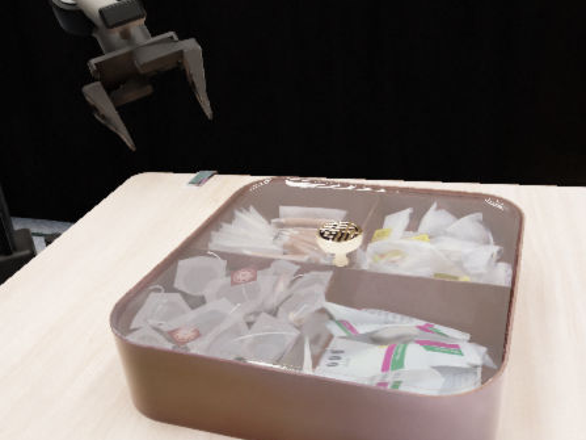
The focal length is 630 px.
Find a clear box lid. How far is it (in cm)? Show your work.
Location: (426, 298)
Edges: (167, 258), (508, 302)
Size in the image = sqrt((508 - 167)^2 + (302 - 258)^2) = 344 px
True size ≈ 25.0 cm
Distance from the camera = focal length * true size / size in the image = 630 * 25.0 / 344 = 45.8 cm
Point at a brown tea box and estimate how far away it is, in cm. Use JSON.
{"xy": [468, 418], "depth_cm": 34.2}
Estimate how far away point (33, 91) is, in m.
1.865
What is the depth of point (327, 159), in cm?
183.1
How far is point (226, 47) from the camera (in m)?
1.696
